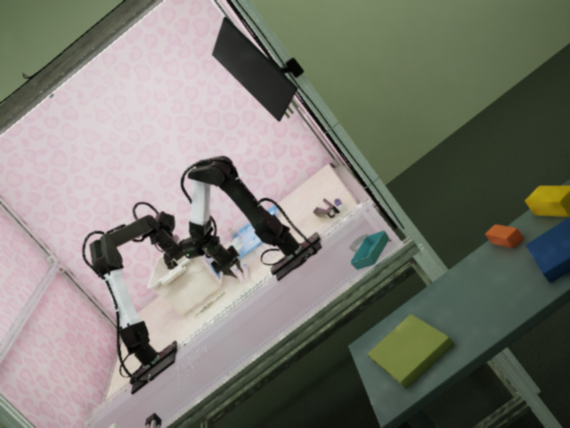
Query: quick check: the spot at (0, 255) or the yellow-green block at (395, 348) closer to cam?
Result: the yellow-green block at (395, 348)
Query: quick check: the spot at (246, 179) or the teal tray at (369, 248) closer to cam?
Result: the teal tray at (369, 248)
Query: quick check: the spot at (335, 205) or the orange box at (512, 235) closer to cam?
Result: the orange box at (512, 235)
